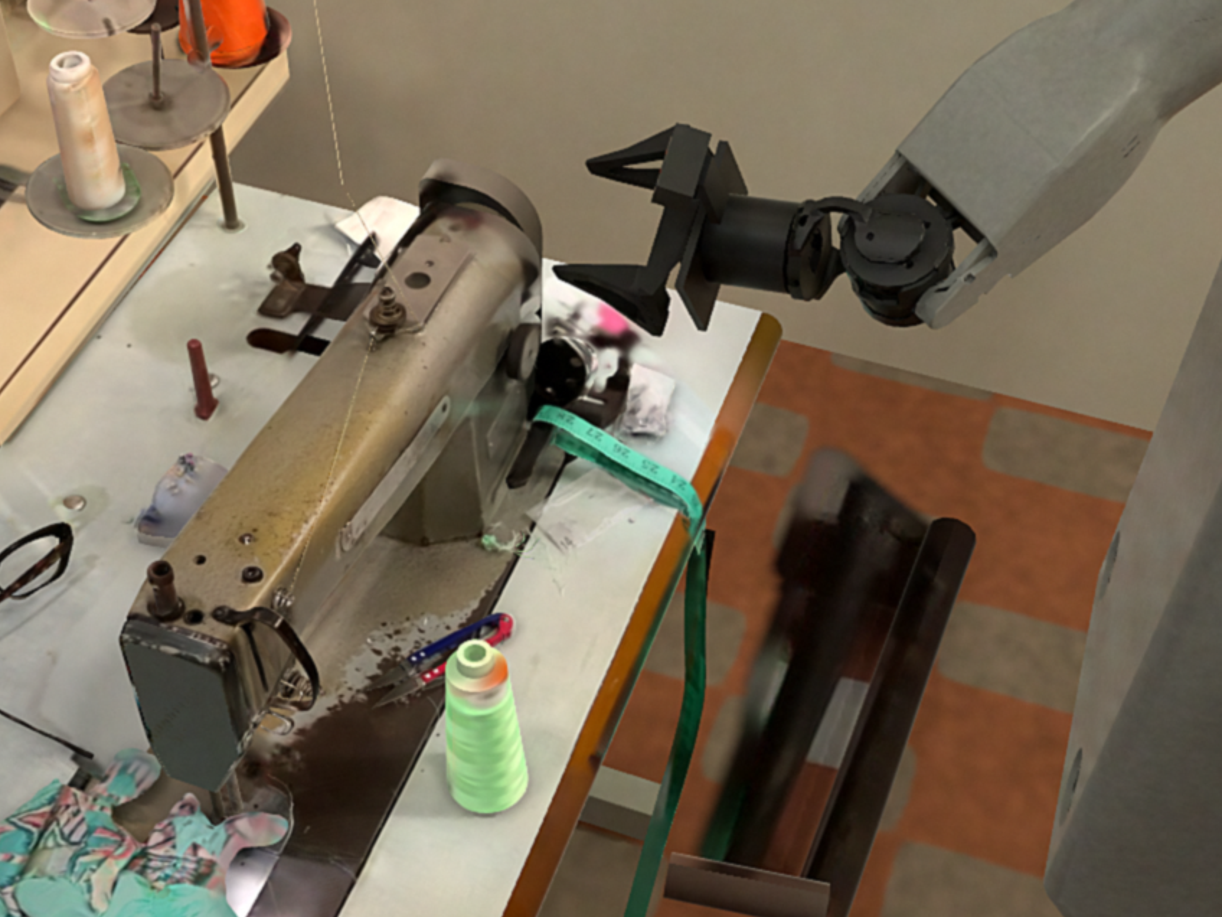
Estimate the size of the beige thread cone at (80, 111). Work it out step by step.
Real span ≈ 11.6 cm
Opposite edges: (69, 52), (100, 208)
Span in pixels = √((100 − 69)² + (208 − 52)²) = 159 px
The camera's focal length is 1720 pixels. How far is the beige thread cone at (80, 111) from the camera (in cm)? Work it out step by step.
Distance = focal length × real span ÷ span in pixels = 1720 × 11.6 ÷ 159 = 125.5 cm
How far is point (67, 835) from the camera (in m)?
1.106
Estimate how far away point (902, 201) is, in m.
1.028
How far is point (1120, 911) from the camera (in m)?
0.658
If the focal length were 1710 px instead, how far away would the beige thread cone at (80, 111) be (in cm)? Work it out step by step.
Distance = focal length × real span ÷ span in pixels = 1710 × 11.6 ÷ 159 = 124.8 cm
